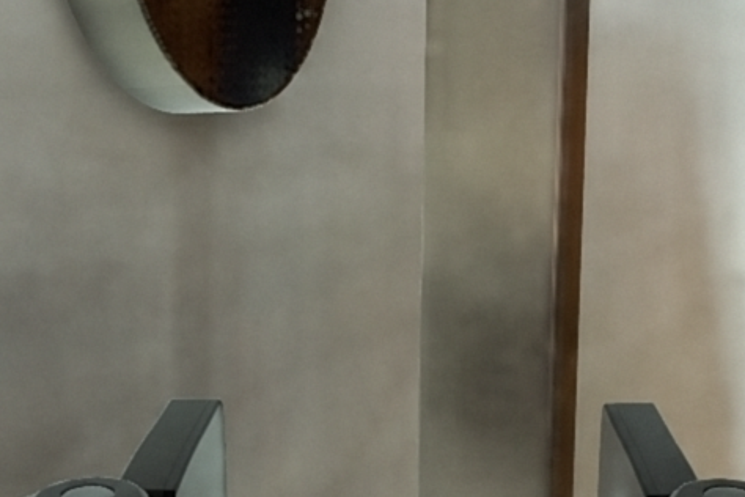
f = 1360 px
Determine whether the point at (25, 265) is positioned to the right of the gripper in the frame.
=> no
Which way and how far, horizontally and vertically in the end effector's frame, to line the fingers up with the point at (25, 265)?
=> 5.3 cm left / 2.7 cm up
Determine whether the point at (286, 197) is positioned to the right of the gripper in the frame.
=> no
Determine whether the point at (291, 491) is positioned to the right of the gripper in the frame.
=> no
